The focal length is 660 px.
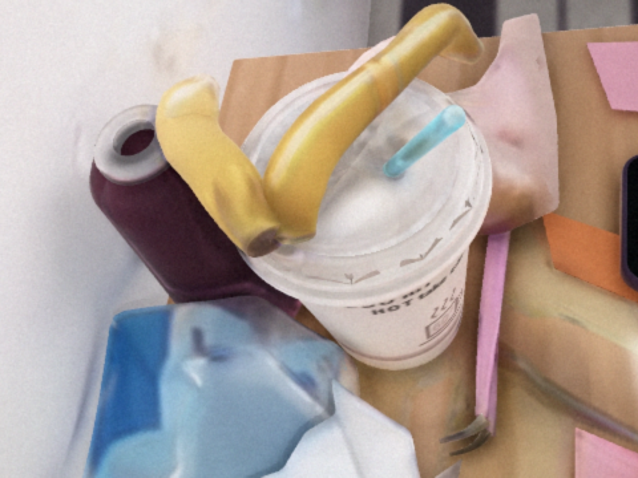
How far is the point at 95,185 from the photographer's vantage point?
0.234 meters

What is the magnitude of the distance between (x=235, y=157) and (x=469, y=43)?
10.4cm

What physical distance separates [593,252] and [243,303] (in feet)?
0.519

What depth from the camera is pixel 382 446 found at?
0.249 m

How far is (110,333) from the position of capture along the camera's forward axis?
0.266 meters

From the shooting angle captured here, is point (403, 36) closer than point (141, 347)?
Yes

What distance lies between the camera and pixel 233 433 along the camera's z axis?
0.255m

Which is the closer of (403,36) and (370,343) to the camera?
(403,36)

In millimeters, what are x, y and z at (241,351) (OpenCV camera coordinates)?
(-31, 45, 262)

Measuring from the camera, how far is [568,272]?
0.972 ft

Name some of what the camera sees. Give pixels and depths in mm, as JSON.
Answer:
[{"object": "banana peel", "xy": [287, 203], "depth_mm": 183}, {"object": "blue drinking straw", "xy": [396, 165], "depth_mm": 194}, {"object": "orange paper sheet", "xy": [585, 247], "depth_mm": 301}]

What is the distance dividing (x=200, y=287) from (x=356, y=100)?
4.53 inches

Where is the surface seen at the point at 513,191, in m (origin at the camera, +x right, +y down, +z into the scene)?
(0.087, -0.021, 0.298)

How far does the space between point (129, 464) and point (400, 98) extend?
6.52 inches

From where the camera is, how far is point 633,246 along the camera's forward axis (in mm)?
286

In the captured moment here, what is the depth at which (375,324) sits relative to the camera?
233 millimetres

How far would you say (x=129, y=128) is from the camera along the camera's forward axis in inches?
9.26

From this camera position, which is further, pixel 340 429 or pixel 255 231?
pixel 340 429
